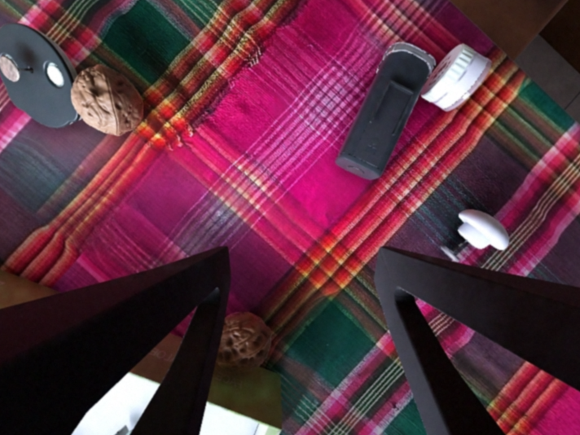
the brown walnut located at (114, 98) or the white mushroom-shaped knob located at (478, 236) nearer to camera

brown walnut

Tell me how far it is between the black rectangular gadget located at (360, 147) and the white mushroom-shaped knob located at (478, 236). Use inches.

3.1

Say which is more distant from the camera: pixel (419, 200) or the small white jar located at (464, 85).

pixel (419, 200)

